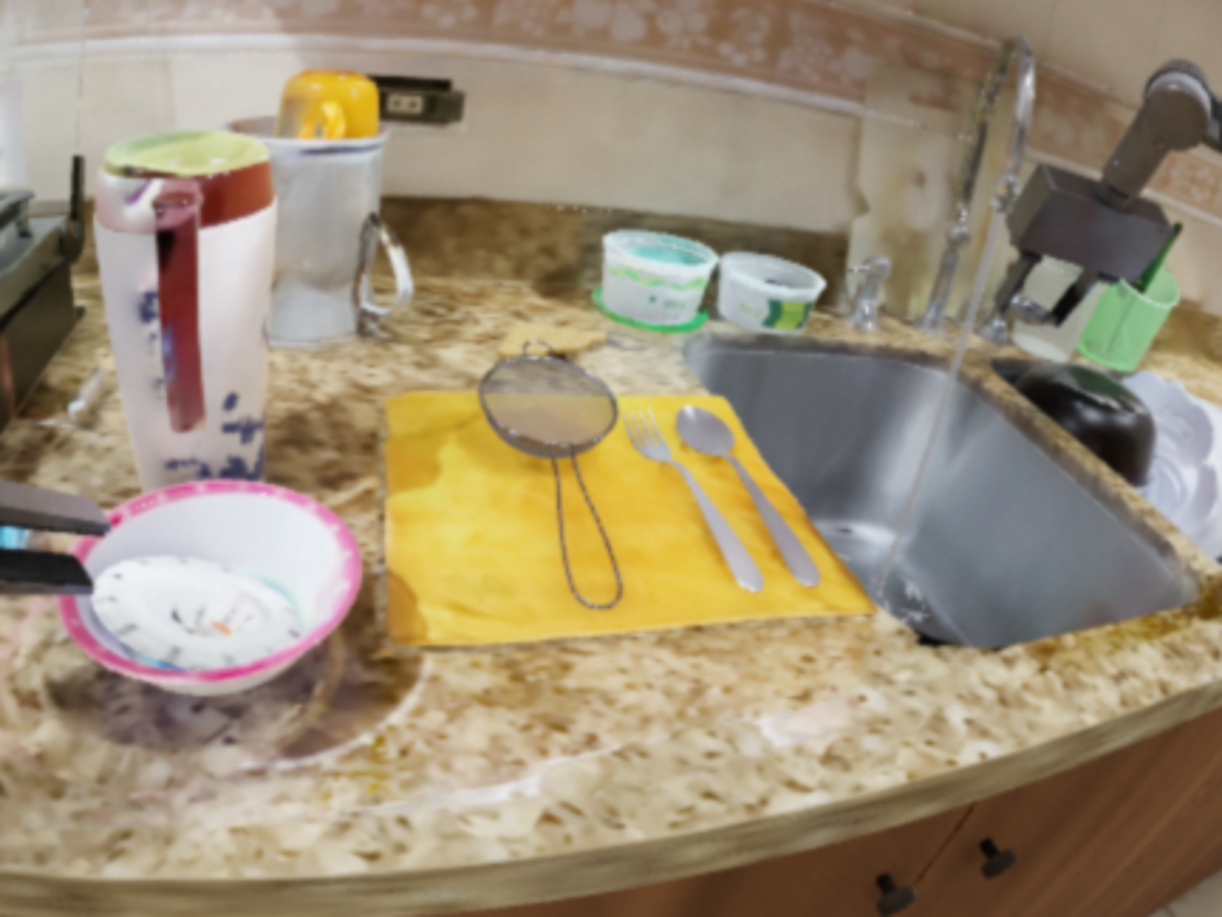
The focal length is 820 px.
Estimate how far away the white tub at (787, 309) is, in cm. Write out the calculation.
Actual size ≈ 9.8 cm
Edge pixels: (719, 282), (811, 305)
Size in pixels = sqrt((811 - 719)^2 + (305 - 282)^2) = 95 px
Distance = focal length * actual size / size in pixels = 820 * 9.8 / 95 = 84.6 cm
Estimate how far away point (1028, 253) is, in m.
0.757
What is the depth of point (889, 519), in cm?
97.1
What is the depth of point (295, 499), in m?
0.388
